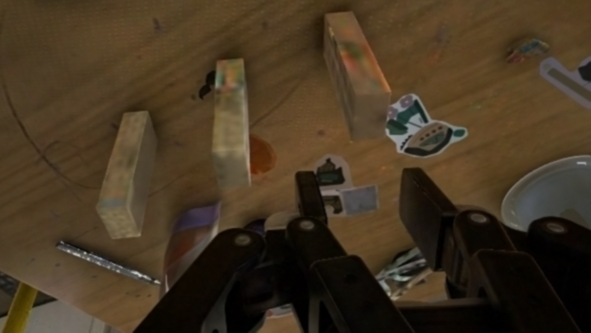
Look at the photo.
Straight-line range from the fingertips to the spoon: two hundred sixty-four millimetres.
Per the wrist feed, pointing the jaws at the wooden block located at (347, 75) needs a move up.
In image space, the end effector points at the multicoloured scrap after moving up.
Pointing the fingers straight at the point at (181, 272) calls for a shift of ninety millimetres to the left and one hundred two millimetres down.
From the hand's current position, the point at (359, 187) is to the right.
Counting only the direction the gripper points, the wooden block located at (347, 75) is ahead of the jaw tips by thirty millimetres.
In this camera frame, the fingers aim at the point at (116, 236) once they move down.
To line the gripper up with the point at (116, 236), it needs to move one hundred twelve millimetres to the left.
